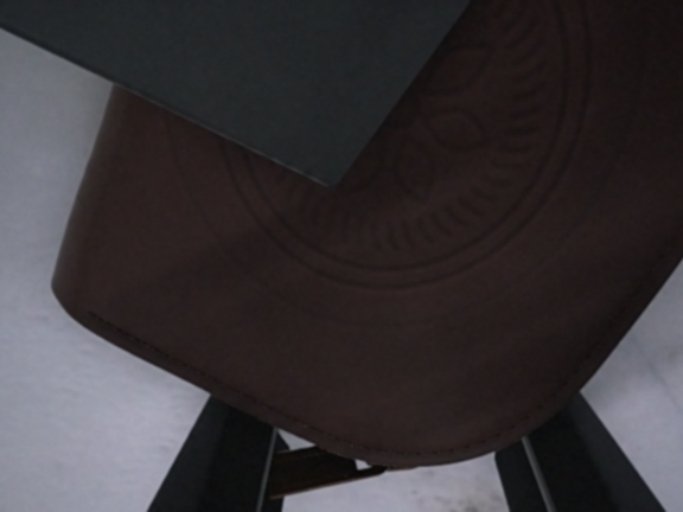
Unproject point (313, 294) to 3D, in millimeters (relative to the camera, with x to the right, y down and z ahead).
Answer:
(-4, 6, 87)

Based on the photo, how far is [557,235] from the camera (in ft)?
0.27

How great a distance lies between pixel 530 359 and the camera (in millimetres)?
90

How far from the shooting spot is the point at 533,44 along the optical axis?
7.3cm

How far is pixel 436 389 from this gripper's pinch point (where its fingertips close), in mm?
32

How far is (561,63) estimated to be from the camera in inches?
2.89

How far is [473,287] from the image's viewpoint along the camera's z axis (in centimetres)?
8.5

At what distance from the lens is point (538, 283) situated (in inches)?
3.35

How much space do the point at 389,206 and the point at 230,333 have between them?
3.1 cm

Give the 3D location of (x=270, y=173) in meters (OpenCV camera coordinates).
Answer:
(-0.009, -0.011, 0.080)

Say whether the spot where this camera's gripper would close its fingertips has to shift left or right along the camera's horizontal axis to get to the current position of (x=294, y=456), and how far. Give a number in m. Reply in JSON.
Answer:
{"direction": "left", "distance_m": 0.019}

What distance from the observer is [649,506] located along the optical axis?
3.24 inches

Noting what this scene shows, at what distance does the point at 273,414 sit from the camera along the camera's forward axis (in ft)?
0.32

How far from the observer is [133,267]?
0.288 ft

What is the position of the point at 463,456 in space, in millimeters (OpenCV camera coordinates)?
(20, 33, 97)

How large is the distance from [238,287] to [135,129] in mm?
26

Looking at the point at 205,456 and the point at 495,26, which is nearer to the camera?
the point at 495,26

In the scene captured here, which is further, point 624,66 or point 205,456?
point 205,456

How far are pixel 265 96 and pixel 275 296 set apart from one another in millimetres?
41

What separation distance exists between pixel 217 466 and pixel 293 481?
0.02 m

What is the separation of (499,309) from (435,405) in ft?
0.06

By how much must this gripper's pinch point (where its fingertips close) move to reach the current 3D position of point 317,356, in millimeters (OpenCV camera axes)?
(-14, -17, -31)
